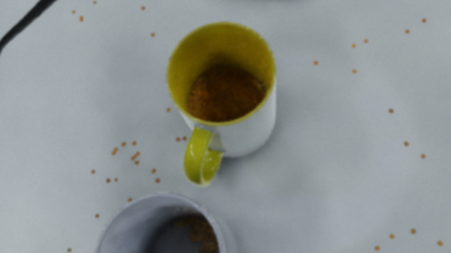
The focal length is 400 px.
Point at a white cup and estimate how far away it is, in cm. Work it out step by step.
Location: (224, 103)
Endpoints: (211, 22), (236, 156)
Apparent size = sqrt((236 - 211)**2 + (156 - 22)**2) = 136 px
Physical size ~ 11.7 cm
Distance = focal length * physical size / apparent size = 400 * 11.7 / 136 = 34.4 cm
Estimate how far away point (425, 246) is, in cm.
33.6
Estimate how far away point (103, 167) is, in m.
0.39
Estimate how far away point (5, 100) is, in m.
0.42
